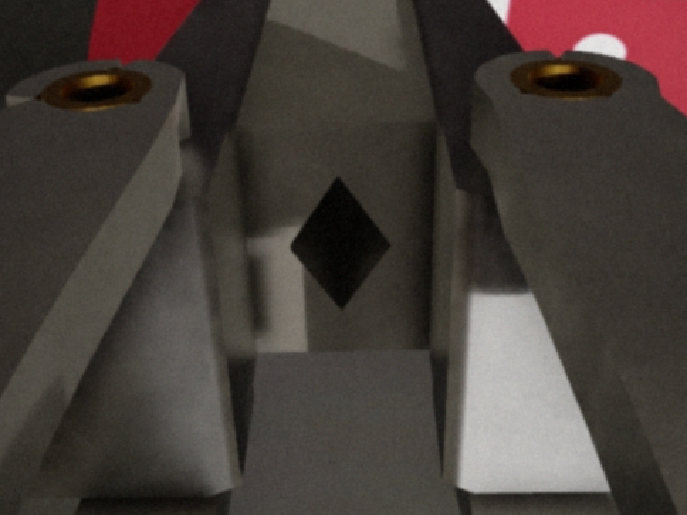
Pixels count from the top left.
farther from lens, point (81, 258) or point (413, 410) = point (413, 410)
distance from point (277, 16) to point (669, 209) (m) = 0.052
point (565, 80) z-depth (m) = 0.050
point (278, 114) depth estimate (m) = 0.060
lens-to-point (669, 209) distance (m) = 0.035
true distance point (278, 114) to point (565, 80) (m) = 0.020
depth reading for point (420, 163) (m) = 0.060
